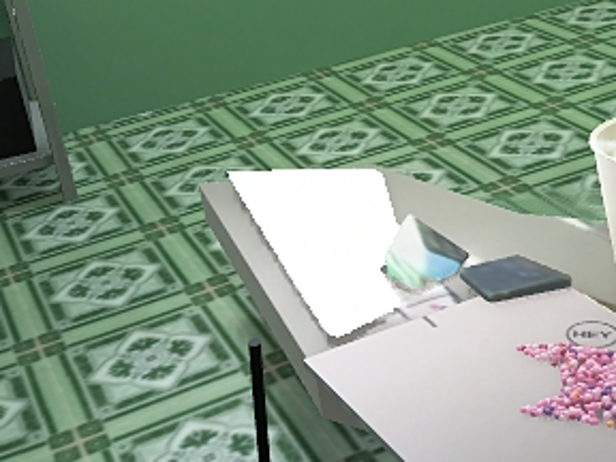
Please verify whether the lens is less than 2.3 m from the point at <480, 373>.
yes
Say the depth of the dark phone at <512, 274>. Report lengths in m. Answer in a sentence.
Along the camera's viewing axis, the dark phone at <512, 274> is 1.38 m out.
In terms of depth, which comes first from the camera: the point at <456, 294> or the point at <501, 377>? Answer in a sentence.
Of the point at <456, 294> and the point at <501, 377>, the shallower in depth is the point at <501, 377>.
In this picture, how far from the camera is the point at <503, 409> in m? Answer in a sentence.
The photo places the point at <503, 409> at a depth of 1.16 m.
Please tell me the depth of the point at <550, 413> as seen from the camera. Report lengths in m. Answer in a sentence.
The distance from the camera to the point at <550, 413> is 1.14 m.
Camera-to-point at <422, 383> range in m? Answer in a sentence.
The distance between the lens and the point at <422, 383> is 1.22 m.
